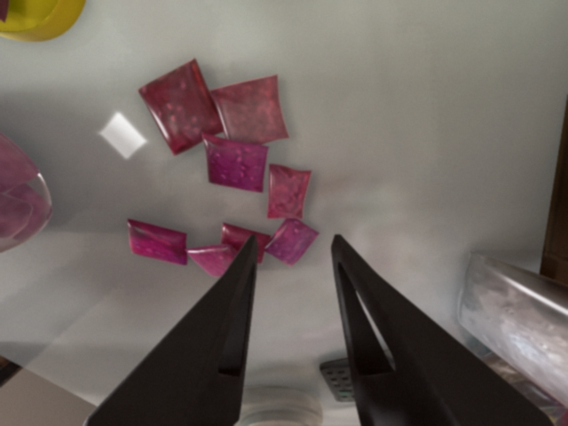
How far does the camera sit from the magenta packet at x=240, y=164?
Approx. 121 millimetres

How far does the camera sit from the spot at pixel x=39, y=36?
Approx. 104 millimetres

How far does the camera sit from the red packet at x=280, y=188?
Approx. 135 millimetres

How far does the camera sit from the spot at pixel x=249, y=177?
Approx. 128 millimetres

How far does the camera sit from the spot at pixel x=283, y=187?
Approx. 135 millimetres

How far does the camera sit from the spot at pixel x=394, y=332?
Approx. 49 millimetres

